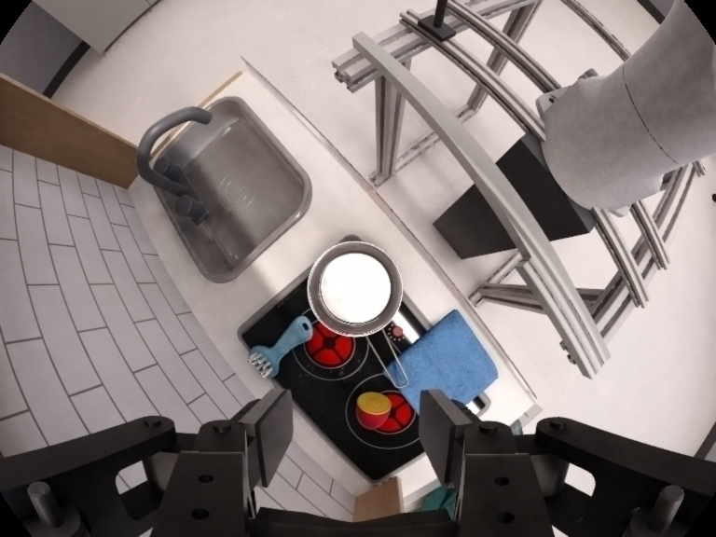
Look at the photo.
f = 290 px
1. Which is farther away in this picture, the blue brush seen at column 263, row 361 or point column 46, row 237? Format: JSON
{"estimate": "blue brush seen at column 263, row 361"}
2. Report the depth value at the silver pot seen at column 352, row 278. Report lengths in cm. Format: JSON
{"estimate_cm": 32.7}
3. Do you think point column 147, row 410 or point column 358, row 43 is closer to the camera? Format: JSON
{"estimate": "point column 147, row 410"}
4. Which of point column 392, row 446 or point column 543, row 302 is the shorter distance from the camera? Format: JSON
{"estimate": "point column 543, row 302"}
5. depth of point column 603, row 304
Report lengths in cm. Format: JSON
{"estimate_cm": 29.9}
